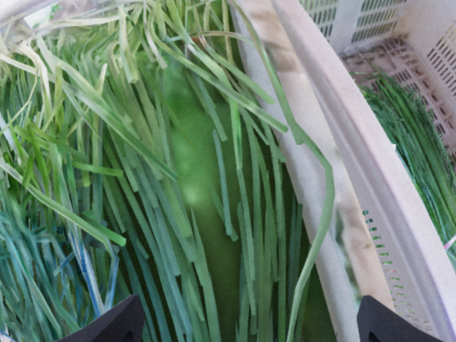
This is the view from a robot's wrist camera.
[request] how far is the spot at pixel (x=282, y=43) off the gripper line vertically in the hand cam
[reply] 9.7 cm up
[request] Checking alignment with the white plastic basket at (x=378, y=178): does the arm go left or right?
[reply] Right
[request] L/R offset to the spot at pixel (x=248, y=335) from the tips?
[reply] 0.2 cm left
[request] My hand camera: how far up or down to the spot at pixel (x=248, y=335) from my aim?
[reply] 10.5 cm down
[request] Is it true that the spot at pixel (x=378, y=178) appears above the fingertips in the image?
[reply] Yes
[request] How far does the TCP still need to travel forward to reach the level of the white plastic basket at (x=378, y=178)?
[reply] Around 12.5 cm
